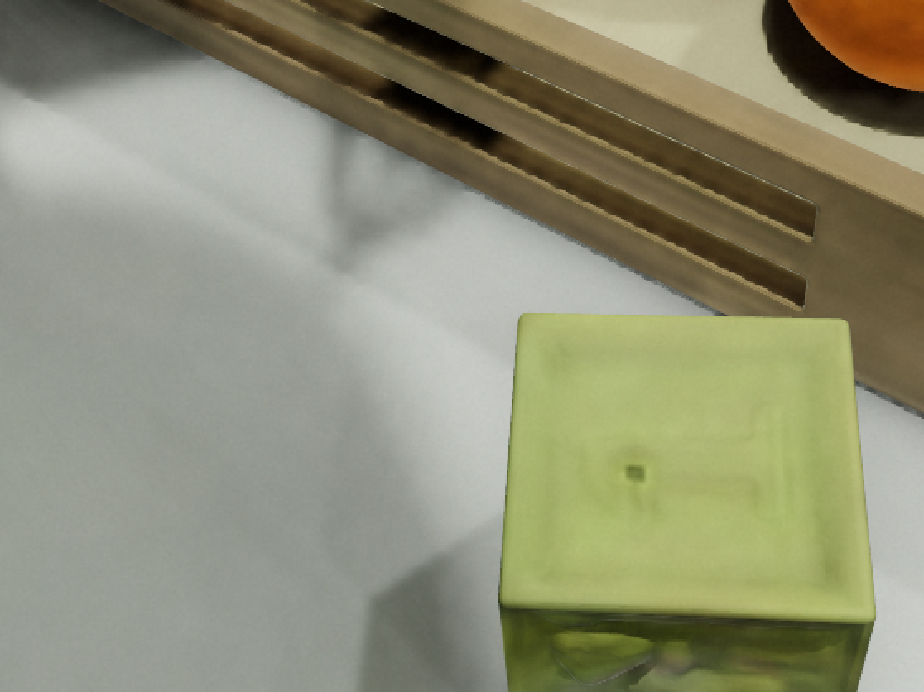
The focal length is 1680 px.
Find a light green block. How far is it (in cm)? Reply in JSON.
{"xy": [621, 499], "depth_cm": 24.9}
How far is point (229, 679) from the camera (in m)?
0.29
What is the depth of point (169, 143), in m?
0.38
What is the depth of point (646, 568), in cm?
24.1
